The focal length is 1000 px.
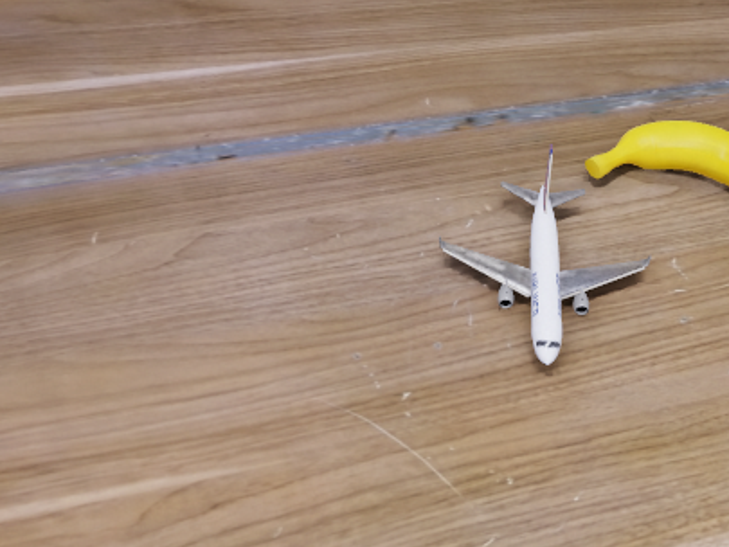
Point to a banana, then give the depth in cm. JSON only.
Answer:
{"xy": [713, 152], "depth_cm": 65.3}

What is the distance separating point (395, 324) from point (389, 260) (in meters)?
0.05

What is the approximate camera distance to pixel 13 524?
481 millimetres

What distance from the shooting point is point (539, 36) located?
797 millimetres

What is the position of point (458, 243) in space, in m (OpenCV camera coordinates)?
(0.058, -0.018, 0.621)

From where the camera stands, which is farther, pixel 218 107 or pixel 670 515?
pixel 218 107

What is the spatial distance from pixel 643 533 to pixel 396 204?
0.27 metres

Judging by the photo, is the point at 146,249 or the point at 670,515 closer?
the point at 670,515

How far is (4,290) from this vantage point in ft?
1.92

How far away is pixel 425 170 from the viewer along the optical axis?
2.203 ft

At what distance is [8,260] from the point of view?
1.978ft

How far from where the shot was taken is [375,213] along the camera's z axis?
63.9 centimetres

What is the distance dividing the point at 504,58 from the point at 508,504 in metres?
0.40

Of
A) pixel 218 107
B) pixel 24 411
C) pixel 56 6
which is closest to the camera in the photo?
pixel 24 411

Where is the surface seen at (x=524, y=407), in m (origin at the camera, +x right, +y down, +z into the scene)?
(0.085, 0.071, 0.531)

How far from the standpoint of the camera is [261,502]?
1.605ft

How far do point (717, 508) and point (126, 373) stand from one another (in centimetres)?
31.1

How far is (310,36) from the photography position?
2.572ft

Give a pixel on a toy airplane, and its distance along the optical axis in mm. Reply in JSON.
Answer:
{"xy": [544, 285], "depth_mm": 563}
